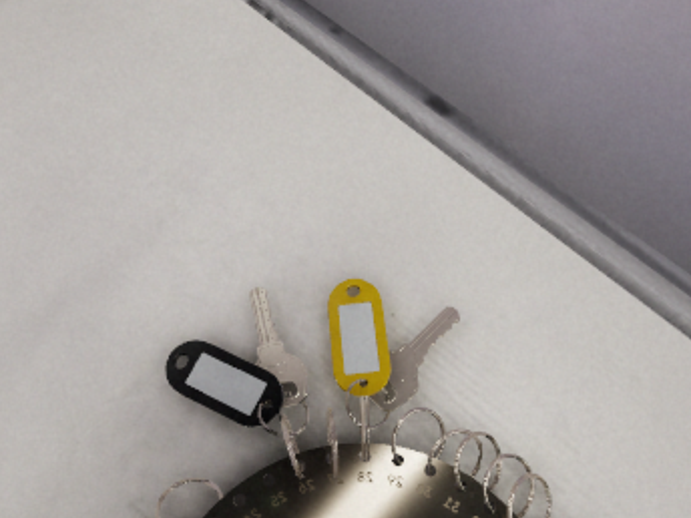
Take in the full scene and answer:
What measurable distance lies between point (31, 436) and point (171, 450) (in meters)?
0.053

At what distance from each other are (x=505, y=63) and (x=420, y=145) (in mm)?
77

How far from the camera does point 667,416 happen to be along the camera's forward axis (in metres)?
0.194

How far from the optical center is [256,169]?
0.778 ft

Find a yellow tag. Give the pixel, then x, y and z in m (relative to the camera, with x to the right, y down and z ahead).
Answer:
(354,340), at (0.003, 0.032, 0.197)

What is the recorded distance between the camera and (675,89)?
22.7 centimetres

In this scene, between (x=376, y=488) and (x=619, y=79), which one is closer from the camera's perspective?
(x=376, y=488)

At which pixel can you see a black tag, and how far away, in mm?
(223, 394), 186 mm

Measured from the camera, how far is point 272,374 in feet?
0.617

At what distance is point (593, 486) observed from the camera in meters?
0.181

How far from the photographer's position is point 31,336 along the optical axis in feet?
0.651

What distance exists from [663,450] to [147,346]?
200mm

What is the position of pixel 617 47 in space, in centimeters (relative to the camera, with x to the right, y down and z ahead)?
(11.6, -9.0, 23.3)

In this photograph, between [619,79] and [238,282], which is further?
[619,79]

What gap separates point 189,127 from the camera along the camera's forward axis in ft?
0.809

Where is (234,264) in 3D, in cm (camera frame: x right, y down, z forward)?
(-4.8, 0.3, 21.6)

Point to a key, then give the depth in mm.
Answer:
(402, 362), 195 mm

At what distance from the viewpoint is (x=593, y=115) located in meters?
0.263

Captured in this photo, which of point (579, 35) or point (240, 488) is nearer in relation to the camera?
point (240, 488)

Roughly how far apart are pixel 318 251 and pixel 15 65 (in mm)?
186
